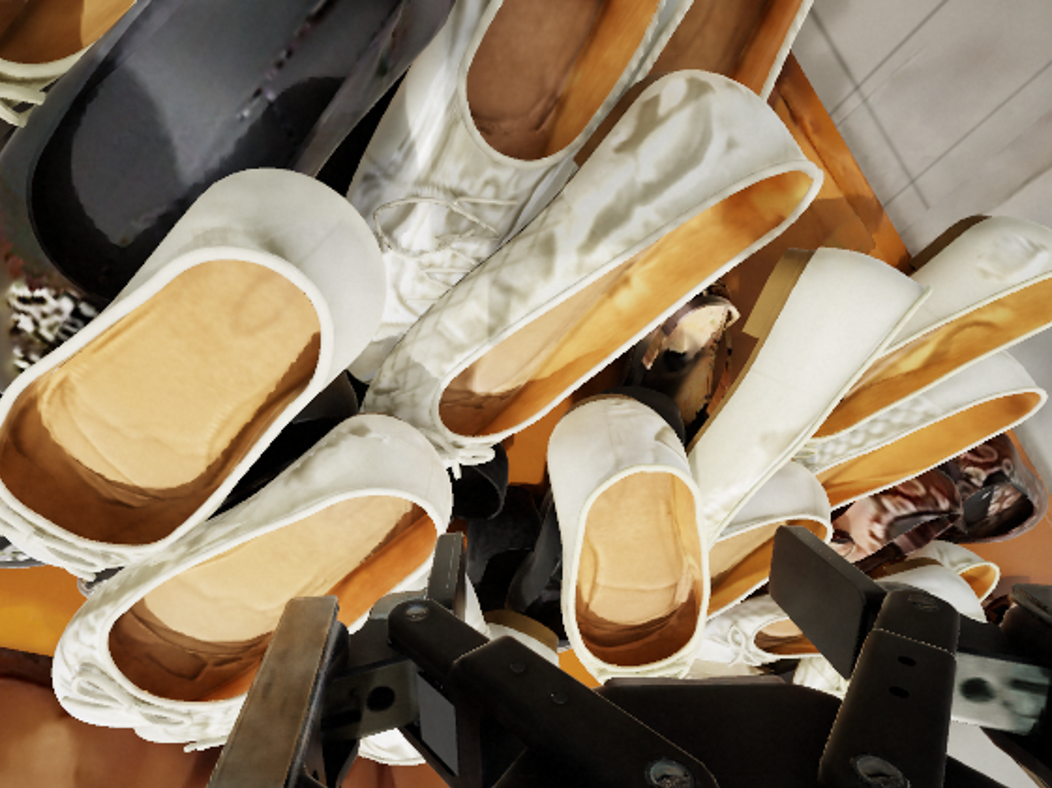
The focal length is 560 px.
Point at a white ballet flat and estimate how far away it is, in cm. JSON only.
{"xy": [631, 458], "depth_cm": 23.0}
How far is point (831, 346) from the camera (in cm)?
27.8
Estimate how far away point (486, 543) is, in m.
0.420
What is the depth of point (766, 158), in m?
0.188
